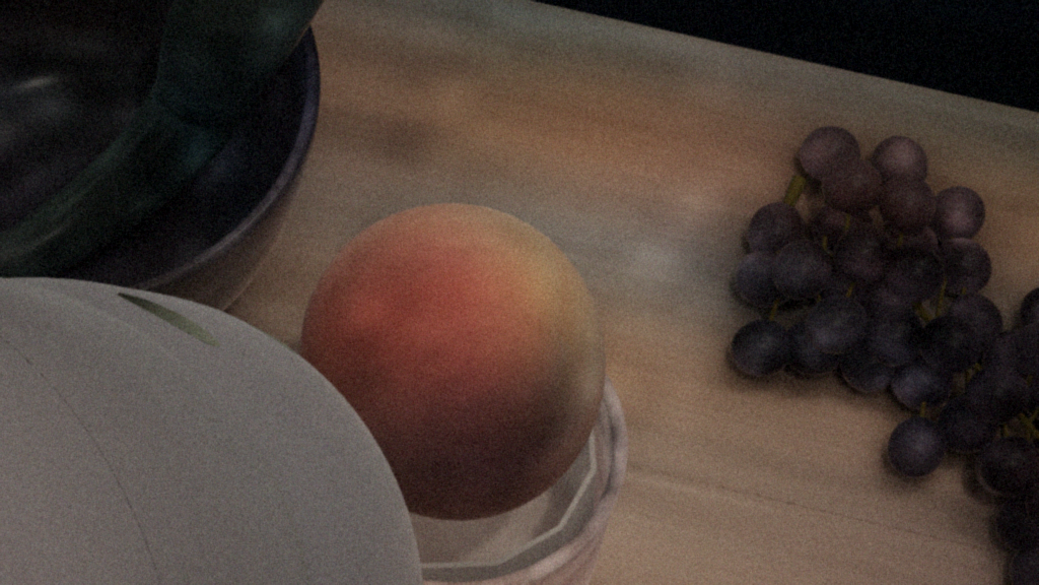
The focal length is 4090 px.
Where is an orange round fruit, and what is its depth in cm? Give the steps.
Pixel: (393, 322)
Edge pixels: (376, 222), (555, 482)
Span in pixels = sqrt((555 - 376)**2 + (482 - 222)**2) = 316 px
Actual span ~ 7.5 cm
Depth = focal length * actual span / span in pixels = 4090 * 7.5 / 316 = 97.1 cm
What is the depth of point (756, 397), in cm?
115.0
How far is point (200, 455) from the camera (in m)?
0.522
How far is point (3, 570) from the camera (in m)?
0.467
